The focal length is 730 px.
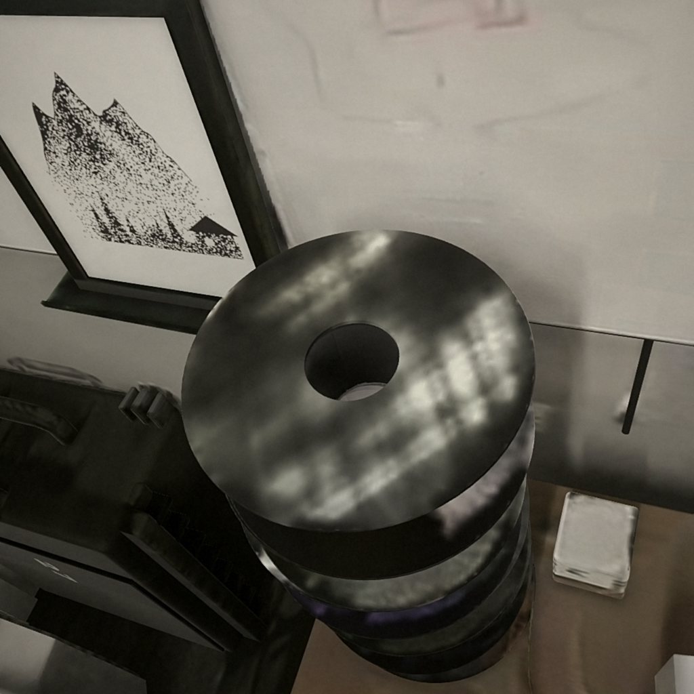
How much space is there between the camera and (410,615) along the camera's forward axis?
514mm

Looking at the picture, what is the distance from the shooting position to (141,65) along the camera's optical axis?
0.527 metres

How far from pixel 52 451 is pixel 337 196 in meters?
0.713

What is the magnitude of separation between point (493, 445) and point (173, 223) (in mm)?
413

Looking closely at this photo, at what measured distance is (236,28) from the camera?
1.618 feet

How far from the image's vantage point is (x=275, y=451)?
37.8 cm

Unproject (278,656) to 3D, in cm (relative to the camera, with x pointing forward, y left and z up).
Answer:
(142.6, 13.3, -60.6)

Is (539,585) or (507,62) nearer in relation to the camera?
(507,62)

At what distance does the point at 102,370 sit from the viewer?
1.099 m

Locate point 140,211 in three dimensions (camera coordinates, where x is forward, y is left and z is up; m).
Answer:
(0.662, 0.188, 0.124)

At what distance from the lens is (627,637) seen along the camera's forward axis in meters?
0.665

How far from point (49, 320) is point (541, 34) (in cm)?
80.1

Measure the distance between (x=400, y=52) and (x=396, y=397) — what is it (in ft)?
0.761

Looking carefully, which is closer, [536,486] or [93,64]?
[93,64]

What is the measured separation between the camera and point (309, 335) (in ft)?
1.375

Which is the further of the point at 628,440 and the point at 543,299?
the point at 628,440

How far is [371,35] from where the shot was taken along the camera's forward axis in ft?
1.523
